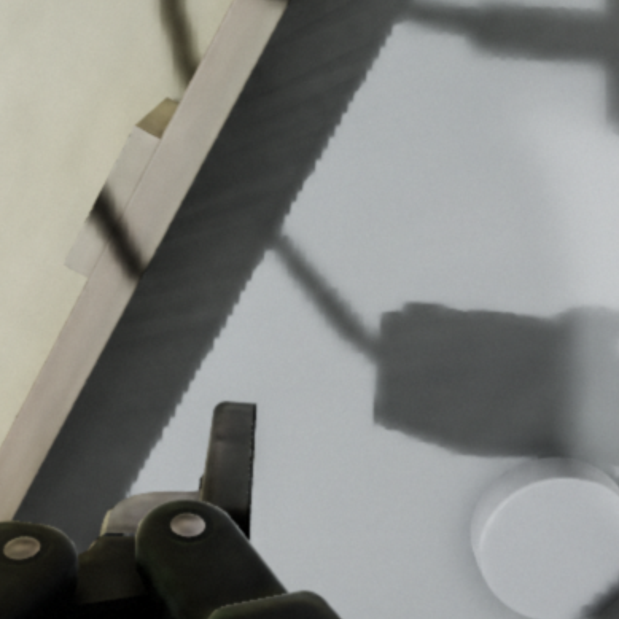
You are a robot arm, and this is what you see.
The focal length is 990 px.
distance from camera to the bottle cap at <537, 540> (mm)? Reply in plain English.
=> Approximately 252 millimetres.
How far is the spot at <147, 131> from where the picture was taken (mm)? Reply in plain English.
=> I'd say 176 millimetres.
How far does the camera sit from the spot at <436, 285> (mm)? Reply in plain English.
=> I'd estimate 242 millimetres.
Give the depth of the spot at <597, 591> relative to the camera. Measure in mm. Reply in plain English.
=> The spot at <597, 591> sits about 257 millimetres away.
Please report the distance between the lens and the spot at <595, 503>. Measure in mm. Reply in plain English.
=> That's 249 millimetres.
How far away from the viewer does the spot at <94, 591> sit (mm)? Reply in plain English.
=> The camera is 113 millimetres from the spot at <94, 591>.
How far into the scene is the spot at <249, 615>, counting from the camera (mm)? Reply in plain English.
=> 95 millimetres.
